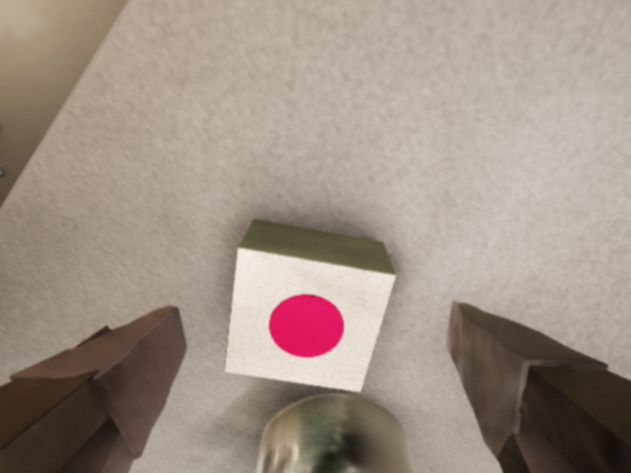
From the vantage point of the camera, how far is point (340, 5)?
84 mm

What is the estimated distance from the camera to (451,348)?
0.085 metres

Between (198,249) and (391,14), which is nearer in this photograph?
(391,14)

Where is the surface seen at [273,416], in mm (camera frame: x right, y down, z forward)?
(-15, 64, 128)

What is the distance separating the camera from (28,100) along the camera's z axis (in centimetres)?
9.3

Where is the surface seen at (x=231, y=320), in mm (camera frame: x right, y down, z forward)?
(-20, 20, 89)

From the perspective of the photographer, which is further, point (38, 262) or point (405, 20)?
point (38, 262)

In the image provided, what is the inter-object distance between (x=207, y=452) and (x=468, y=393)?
0.105 m

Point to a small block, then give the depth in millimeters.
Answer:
(315, 277), 84 millimeters

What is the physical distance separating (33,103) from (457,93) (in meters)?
0.104

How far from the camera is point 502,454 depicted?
2.63 inches

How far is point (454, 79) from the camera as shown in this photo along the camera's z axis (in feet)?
0.291

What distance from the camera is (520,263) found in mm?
106

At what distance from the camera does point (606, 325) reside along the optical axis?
0.113m

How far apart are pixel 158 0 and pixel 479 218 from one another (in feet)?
0.309

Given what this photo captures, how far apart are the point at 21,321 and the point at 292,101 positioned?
10.8cm

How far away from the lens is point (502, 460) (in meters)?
0.067
